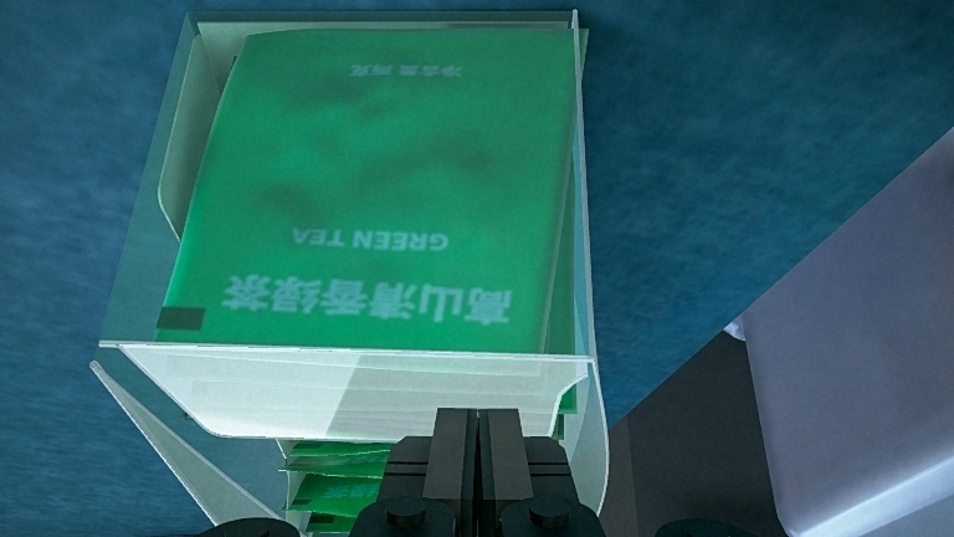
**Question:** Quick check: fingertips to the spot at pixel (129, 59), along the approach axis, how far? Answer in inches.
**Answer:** 4.1 in forward.

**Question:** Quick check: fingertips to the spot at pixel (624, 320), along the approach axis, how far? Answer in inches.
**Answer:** 7.9 in forward.

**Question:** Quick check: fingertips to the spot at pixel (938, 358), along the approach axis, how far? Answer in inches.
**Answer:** 11.7 in forward.

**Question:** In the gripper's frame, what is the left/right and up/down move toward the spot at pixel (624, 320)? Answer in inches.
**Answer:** The in-plane displacement from the gripper axis to the spot at pixel (624, 320) amounts to 2.2 in to the right and 1.1 in down.

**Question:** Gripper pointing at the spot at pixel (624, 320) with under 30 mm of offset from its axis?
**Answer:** no

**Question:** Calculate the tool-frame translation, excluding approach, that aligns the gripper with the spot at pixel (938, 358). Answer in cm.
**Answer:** Shift 22.7 cm to the right and 7.3 cm down.

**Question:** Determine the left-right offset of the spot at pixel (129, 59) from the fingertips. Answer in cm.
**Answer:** My estimate is 9.1 cm to the left.

